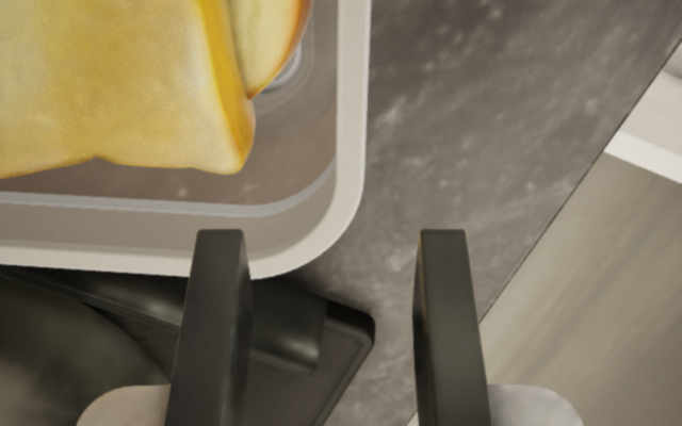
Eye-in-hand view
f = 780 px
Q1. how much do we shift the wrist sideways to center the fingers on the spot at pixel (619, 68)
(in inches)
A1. right by 3.2 in

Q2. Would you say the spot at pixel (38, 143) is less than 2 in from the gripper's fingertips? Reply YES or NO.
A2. NO

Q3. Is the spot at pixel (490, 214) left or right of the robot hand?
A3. right

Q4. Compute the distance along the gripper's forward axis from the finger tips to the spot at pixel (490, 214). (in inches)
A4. approx. 3.7 in

